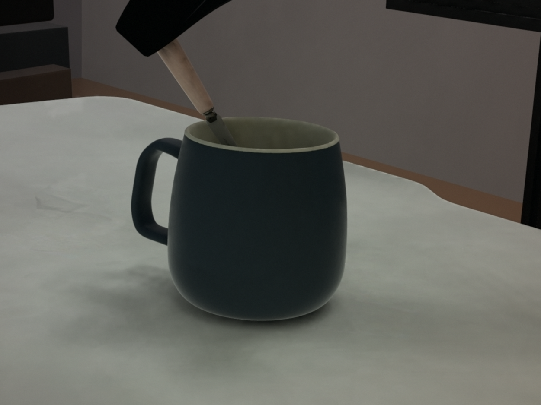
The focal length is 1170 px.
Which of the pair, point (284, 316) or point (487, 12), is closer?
point (284, 316)

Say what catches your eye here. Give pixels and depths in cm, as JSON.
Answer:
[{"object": "dark blue mug", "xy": [233, 211], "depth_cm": 54.4}, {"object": "spoon", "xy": [196, 95], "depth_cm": 56.6}]

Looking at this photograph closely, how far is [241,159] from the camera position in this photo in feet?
1.78

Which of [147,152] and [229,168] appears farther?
[147,152]

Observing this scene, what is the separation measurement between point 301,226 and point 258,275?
0.03m

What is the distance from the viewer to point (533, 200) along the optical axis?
1.17 meters

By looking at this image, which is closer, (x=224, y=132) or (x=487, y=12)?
(x=224, y=132)

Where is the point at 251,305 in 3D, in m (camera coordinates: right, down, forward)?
(-0.009, 0.049, 0.555)

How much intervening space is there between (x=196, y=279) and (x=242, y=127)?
0.09 m

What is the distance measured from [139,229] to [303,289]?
0.11 metres

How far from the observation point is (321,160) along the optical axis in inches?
21.77

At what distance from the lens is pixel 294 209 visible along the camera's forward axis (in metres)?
0.55

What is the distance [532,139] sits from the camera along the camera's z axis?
1.16 m

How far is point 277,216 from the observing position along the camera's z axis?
54.4 cm

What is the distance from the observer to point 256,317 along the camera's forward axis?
56.2cm

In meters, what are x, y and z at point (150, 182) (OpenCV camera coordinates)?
(-0.064, -0.011, 0.625)

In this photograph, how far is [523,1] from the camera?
98.3 cm

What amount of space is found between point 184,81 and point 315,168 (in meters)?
0.08
